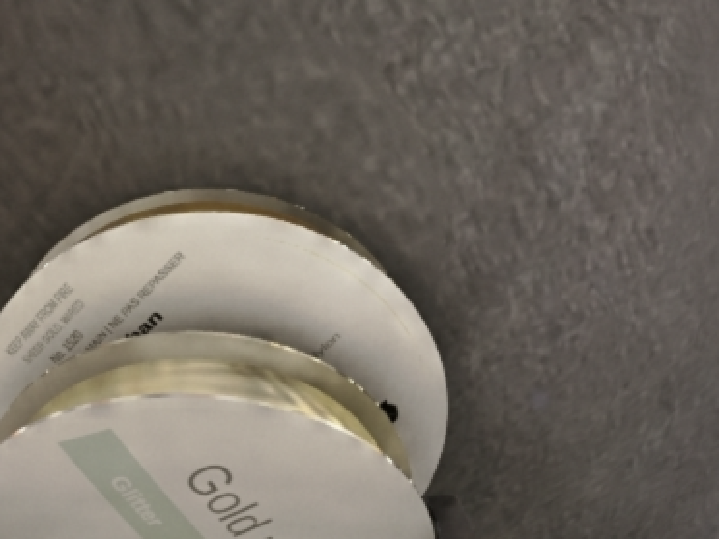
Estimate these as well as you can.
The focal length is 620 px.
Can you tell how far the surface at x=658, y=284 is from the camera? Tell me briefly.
It's about 157 millimeters away.
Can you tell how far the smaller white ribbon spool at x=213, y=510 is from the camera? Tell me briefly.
It's about 85 millimeters away.
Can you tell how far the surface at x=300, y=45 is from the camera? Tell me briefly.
It's about 117 millimeters away.
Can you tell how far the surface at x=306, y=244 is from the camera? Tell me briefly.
It's about 110 millimeters away.
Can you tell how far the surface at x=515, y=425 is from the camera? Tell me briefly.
It's about 161 millimeters away.
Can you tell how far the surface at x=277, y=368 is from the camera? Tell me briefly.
It's about 100 millimeters away.
